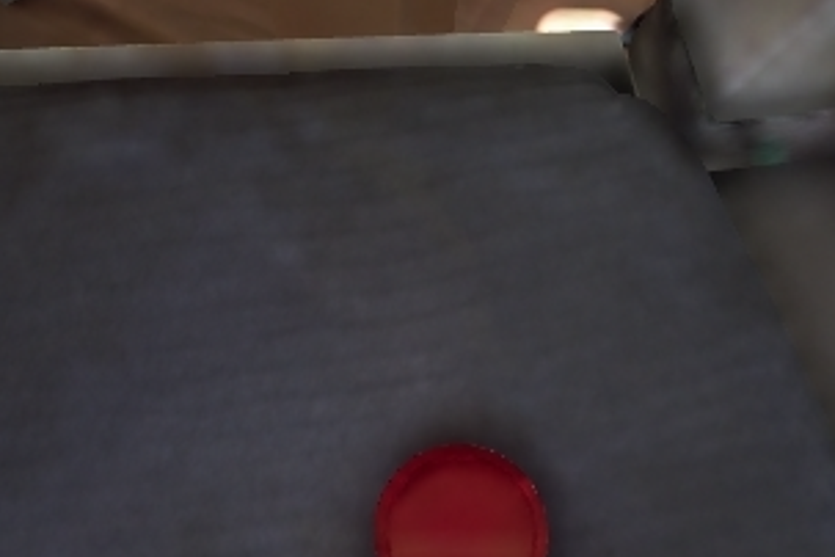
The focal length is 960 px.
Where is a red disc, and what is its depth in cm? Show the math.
Position in the image: (467, 550)
Edges: (375, 533), (547, 533)
Size in the image = 547 - 375 = 172 px
Physical size: about 3.3 cm
Depth = focal length * physical size / size in the image = 960 * 3.3 / 172 = 18.4 cm
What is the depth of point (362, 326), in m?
0.198
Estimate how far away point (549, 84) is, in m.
0.210
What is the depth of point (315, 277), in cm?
19.9
